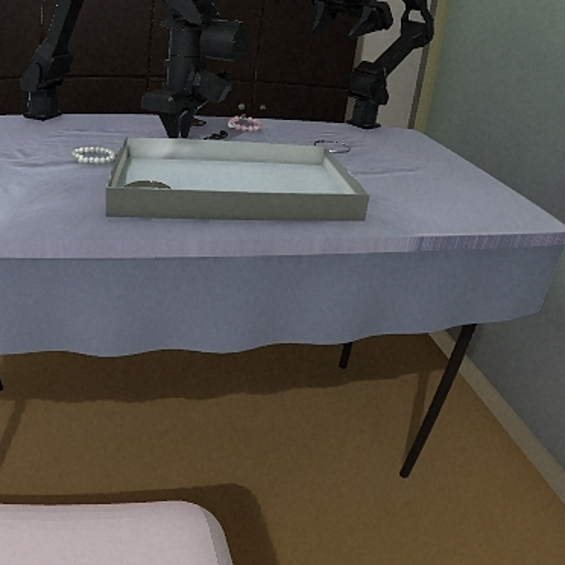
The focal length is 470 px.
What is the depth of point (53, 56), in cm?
81.6
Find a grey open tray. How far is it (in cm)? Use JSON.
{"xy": [290, 183], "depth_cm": 72.1}
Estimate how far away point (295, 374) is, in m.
1.40
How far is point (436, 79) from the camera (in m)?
1.62
